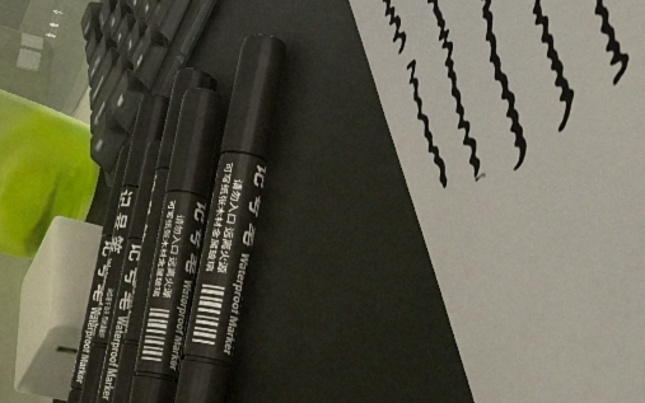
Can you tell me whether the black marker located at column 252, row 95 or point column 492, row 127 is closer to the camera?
point column 492, row 127
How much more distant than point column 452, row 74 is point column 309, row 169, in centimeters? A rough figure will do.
6 centimeters
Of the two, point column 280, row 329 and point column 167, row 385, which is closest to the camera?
point column 280, row 329
